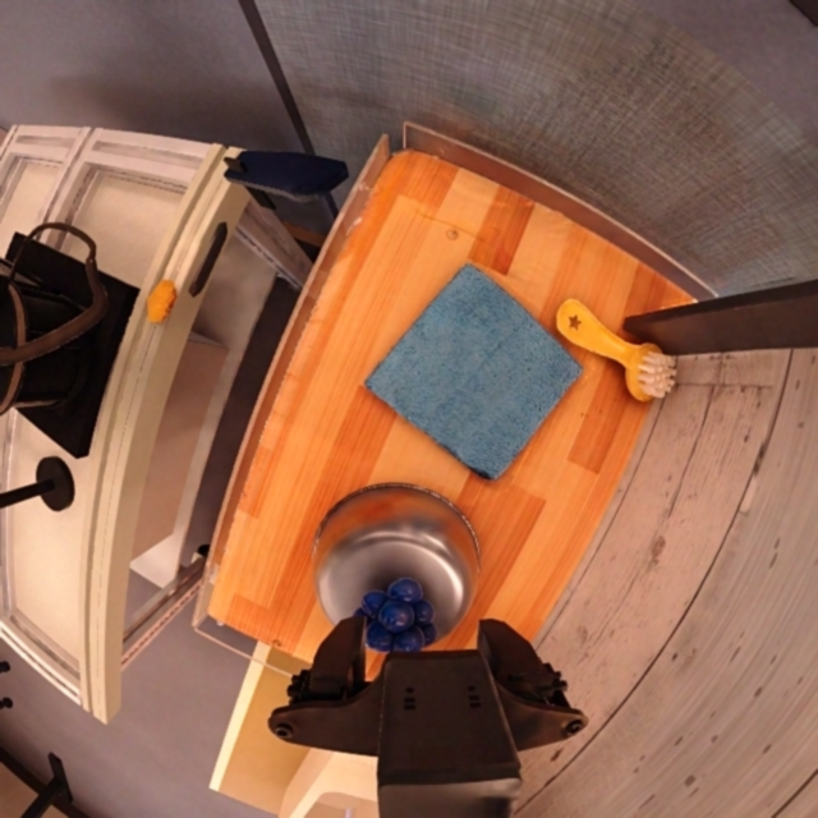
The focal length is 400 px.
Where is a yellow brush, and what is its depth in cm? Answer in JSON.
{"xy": [592, 338], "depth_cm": 26.0}
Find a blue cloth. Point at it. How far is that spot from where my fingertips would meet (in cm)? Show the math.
Where the fingertips would meet: at (421, 642), depth ≈ 15.9 cm
Blue cloth: at (469, 391), depth ≈ 25.6 cm
Forward = object depth − fingertip depth = 25.6 − 15.9 = 9.7 cm
Right of the fingertips ≈ 3.3 cm
Down from the fingertips ≈ -11.5 cm
Total distance = √(forward² + right² + down²) = √(9.7² + 3.3² + (-11.5)²) = 15.4 cm
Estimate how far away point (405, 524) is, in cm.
22.2
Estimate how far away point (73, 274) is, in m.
0.245
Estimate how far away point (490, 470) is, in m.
0.256
